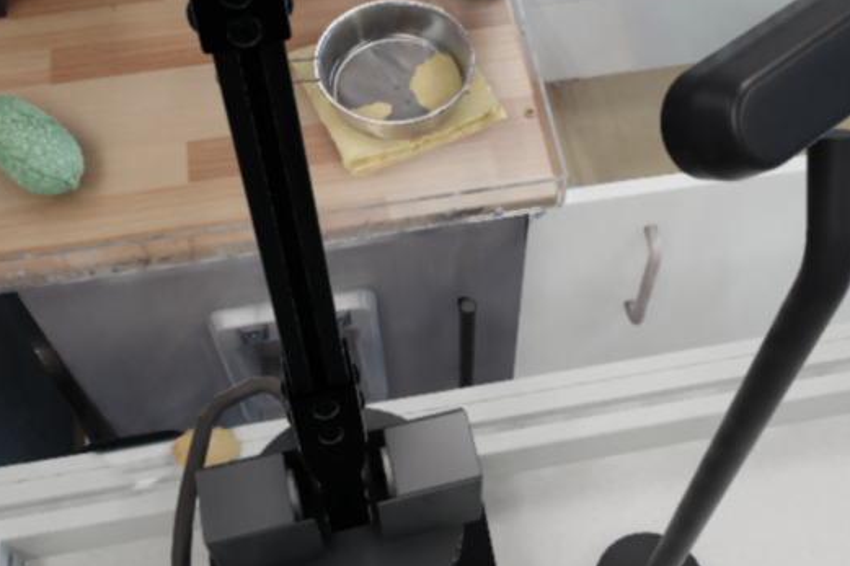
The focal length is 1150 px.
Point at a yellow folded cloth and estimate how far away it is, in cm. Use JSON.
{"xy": [485, 101], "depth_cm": 71.7}
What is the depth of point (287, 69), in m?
0.321
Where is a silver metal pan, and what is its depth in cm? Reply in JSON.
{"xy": [377, 48], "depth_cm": 74.4}
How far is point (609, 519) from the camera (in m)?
0.632
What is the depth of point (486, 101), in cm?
71.7
